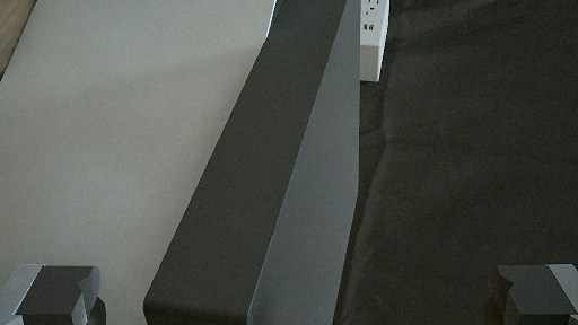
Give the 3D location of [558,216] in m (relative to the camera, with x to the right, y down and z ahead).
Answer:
(0.334, 0.066, 0.852)

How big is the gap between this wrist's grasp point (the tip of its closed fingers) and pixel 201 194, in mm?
31

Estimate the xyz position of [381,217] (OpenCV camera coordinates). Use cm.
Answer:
(11.7, 7.0, 87.5)

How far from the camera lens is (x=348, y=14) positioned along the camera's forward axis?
0.727 feet

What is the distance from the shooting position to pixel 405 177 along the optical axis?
0.911 meters

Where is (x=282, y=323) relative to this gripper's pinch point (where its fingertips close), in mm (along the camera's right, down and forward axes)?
(-3, 12, 24)

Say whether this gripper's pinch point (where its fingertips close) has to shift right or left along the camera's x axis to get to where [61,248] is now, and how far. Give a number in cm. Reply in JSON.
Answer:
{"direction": "left", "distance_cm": 5.9}

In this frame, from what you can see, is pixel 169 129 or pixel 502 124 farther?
pixel 502 124

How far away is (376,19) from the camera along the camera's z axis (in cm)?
102.7

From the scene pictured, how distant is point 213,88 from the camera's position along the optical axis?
194 millimetres

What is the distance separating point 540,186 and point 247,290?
823mm

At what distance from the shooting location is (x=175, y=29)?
0.676 feet

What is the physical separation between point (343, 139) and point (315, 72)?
0.196 ft

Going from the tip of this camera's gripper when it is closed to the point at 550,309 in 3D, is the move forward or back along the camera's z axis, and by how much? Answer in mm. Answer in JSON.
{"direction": "back", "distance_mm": 20}

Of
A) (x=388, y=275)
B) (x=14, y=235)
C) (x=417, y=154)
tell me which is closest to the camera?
(x=14, y=235)

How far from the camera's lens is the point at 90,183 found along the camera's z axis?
0.184 metres

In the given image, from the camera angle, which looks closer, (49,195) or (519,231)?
(49,195)

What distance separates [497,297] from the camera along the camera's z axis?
12.6cm

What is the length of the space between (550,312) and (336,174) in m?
0.122

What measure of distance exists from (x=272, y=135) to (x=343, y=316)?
65.7cm

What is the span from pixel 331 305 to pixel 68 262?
109mm

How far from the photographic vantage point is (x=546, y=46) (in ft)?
3.484

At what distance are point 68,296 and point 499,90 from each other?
0.963 meters

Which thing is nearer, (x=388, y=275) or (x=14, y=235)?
(x=14, y=235)

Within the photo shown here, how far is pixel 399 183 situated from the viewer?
0.906 metres

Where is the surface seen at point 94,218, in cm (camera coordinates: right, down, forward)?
(-5.0, 1.4, 17.8)

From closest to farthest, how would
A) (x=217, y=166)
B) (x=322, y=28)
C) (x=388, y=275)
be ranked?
1. (x=217, y=166)
2. (x=322, y=28)
3. (x=388, y=275)
